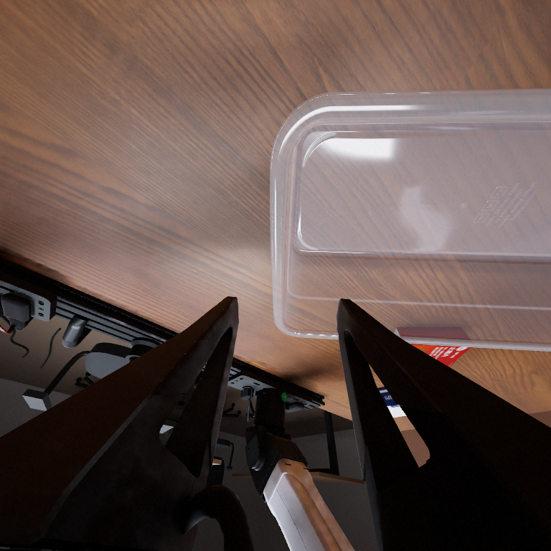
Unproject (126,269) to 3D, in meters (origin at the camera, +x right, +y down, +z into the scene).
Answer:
(-0.189, -0.008, 0.245)

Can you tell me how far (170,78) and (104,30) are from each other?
1.56 inches

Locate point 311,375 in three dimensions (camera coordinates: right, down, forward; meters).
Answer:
(0.076, 0.215, 0.414)

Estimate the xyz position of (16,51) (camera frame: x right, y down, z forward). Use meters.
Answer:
(-0.168, -0.146, 0.125)

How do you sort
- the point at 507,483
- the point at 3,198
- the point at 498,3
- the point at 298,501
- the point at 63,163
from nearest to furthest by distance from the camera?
the point at 507,483 < the point at 498,3 < the point at 63,163 < the point at 3,198 < the point at 298,501

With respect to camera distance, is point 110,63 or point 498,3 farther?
point 110,63

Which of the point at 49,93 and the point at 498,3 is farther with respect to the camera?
the point at 49,93

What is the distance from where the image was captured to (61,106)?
0.14 m

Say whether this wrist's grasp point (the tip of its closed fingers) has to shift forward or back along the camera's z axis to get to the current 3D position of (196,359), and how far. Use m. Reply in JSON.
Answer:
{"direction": "back", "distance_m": 0.042}

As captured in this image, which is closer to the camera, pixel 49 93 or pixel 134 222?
pixel 49 93

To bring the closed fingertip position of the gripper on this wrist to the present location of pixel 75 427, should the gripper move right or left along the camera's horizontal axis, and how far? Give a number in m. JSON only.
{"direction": "left", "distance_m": 0.039}

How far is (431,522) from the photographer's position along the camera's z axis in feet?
0.12

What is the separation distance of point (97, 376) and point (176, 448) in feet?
5.54

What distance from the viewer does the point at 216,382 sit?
0.256 ft

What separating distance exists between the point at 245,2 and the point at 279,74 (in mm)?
34

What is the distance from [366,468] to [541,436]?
0.06 meters

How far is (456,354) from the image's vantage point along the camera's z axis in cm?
27.5

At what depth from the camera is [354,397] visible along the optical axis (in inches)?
2.91

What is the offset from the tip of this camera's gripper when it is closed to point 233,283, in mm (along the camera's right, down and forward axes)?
(-60, -7, 150)

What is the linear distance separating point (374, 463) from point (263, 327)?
0.25 meters

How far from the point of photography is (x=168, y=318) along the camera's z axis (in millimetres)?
310

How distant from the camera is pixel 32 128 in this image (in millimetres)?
152

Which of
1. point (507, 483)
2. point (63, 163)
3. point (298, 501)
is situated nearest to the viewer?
point (507, 483)

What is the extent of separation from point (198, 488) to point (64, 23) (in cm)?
24.9

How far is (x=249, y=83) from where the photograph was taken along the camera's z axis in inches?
5.04

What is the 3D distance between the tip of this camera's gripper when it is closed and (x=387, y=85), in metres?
0.16

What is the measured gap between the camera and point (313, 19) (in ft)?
0.36
